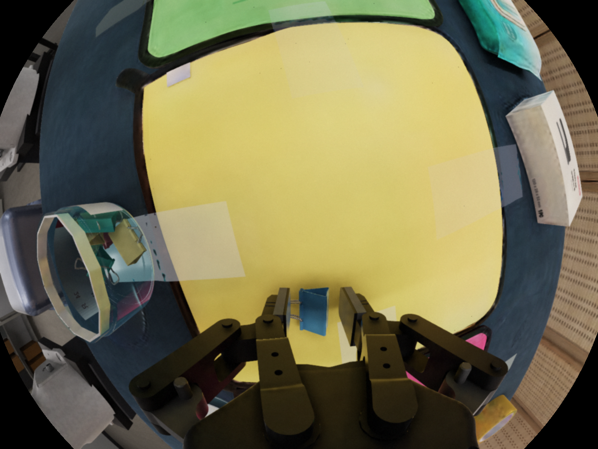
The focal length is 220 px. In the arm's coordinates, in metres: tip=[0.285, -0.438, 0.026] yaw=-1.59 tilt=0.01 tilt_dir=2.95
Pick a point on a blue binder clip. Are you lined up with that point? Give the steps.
Blue binder clip: at (309, 311)
Where the gripper would land: (315, 302)
Gap right in the image ≈ -0.004 m
Gap up in the image ≈ -0.008 m
Image right, in the arm's axes = (cos(yaw), sin(yaw)) = (cos(-1.59), sin(-1.59)) = (-0.019, -1.000)
Image up, in the arm's axes = (-sin(yaw), cos(yaw)) = (1.000, -0.019)
Move = gap right * image right + gap up * image up = -0.004 * (-0.019, -1.000) + (-0.008) * (1.000, -0.019) = (-0.008, 0.004) m
Goal = tip + move = (0.285, -0.438) + (-0.008, 0.004) = (0.277, -0.434) m
Length of the move = sqrt((-0.008)^2 + 0.004^2) = 0.009 m
Lined up (within 0.02 m)? 0.009 < 0.02, so yes
